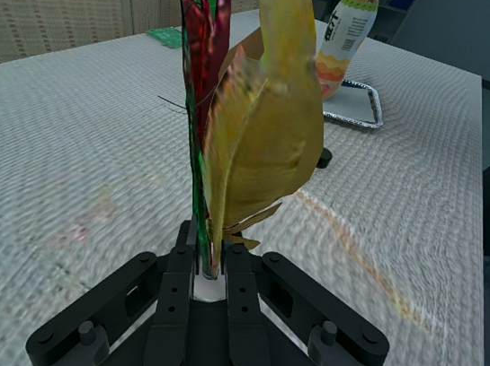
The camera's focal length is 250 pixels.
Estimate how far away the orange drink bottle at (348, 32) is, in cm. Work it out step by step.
Real size: about 6.8 cm
Endpoints: (328, 22), (363, 40)
Size in pixels = sqrt((363 - 328)^2 + (40 - 22)^2) = 39 px
Depth = focal length * real size / size in pixels = 250 * 6.8 / 39 = 43.6 cm
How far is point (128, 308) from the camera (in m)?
0.12
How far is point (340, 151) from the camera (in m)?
0.41
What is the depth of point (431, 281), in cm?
26.7
